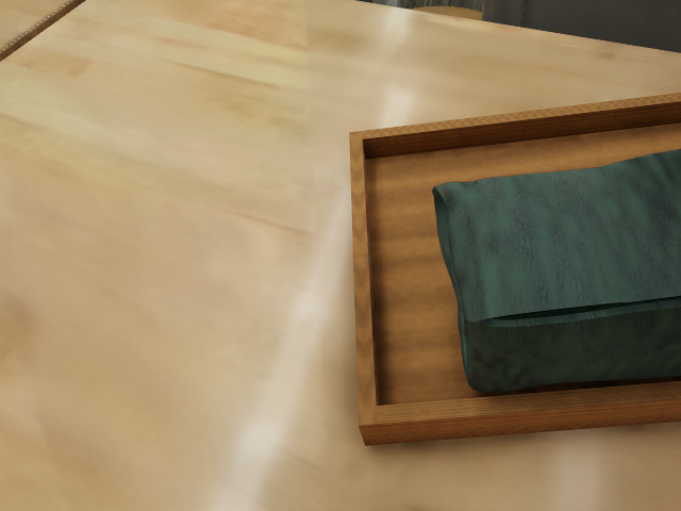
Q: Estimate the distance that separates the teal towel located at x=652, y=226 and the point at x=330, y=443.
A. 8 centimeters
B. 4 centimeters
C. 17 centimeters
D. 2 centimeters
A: C. 17 centimeters
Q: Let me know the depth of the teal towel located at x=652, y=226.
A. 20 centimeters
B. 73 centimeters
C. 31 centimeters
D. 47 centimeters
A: A. 20 centimeters
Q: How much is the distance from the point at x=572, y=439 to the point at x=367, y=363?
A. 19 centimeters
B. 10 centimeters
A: B. 10 centimeters
